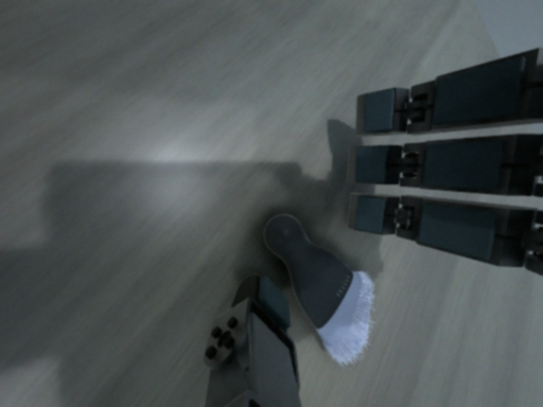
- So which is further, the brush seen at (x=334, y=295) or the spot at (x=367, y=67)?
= spot at (x=367, y=67)
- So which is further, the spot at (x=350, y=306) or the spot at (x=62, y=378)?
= spot at (x=350, y=306)
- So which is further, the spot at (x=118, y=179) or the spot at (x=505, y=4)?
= spot at (x=505, y=4)
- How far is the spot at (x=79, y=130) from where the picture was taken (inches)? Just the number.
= 4
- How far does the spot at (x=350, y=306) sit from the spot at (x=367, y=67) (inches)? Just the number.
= 8
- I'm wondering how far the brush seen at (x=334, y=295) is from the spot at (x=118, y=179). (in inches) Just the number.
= 5
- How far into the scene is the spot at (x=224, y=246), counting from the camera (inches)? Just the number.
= 5
